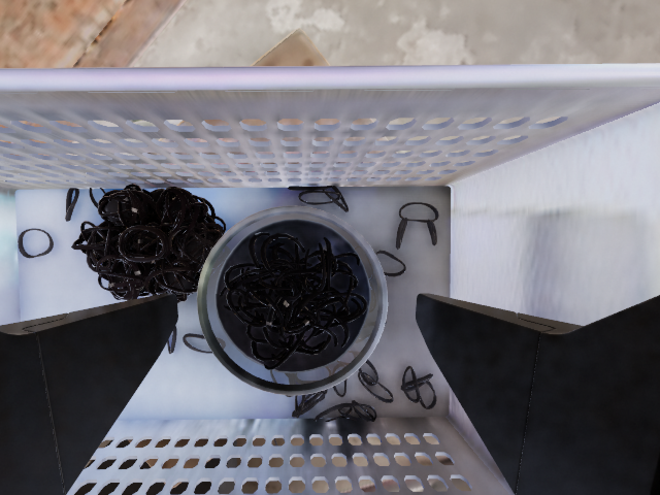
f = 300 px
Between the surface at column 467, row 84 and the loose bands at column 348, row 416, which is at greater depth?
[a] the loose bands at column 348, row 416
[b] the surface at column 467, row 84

a

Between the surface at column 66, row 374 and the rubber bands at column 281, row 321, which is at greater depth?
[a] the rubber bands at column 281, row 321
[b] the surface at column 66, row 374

a

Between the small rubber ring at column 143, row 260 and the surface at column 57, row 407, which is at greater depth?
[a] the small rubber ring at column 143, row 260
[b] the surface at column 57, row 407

a

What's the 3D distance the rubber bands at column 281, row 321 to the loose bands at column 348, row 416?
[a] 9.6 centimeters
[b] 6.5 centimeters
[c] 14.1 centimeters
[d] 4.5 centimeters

a

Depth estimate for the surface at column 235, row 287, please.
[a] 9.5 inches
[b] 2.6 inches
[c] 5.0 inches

c

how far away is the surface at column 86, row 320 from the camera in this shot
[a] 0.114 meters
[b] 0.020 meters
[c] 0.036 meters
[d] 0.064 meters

d

